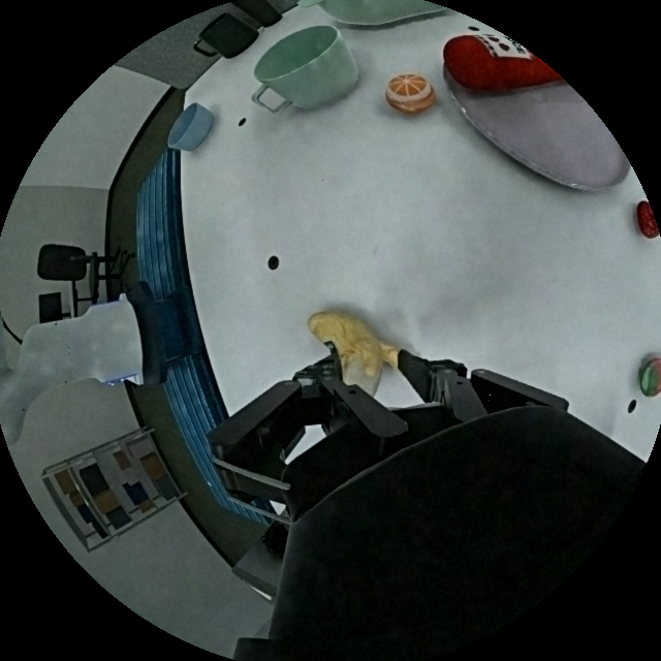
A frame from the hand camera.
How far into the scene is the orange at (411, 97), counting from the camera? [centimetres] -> about 15.5 centimetres
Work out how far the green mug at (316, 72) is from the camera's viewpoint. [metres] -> about 0.157 metres
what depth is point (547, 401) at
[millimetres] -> about 63 millimetres
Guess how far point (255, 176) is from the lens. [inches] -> about 11.6 inches
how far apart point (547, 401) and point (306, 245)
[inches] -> about 10.9 inches
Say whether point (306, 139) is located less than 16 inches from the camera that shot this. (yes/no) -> yes
